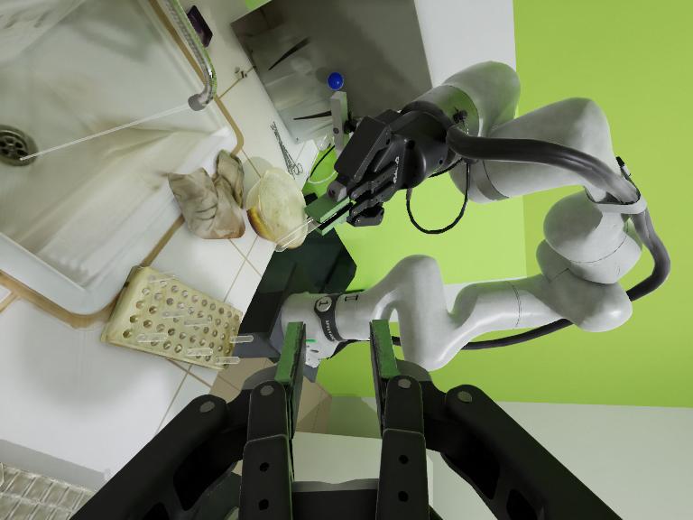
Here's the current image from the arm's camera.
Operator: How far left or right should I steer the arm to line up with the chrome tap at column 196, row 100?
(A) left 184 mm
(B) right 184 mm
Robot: (A) left 184 mm
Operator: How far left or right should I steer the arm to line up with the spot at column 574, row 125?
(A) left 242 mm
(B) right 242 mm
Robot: (B) right 242 mm
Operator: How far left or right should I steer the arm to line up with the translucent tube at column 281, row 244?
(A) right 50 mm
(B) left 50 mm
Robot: (B) left 50 mm
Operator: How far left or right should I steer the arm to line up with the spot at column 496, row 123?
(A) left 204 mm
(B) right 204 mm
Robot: (B) right 204 mm
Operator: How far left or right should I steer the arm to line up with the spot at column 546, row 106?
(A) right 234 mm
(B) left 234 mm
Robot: (A) right 234 mm
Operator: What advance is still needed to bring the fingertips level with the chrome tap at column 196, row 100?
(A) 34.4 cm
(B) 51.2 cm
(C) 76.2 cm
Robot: (A) 34.4 cm
